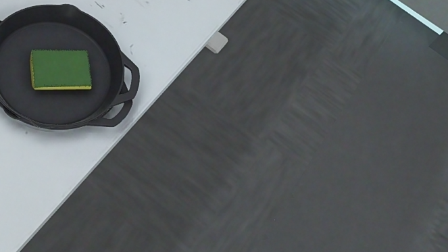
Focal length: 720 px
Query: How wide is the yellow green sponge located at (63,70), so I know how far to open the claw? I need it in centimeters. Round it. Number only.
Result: 9
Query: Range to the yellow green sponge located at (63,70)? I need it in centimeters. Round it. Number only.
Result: 113
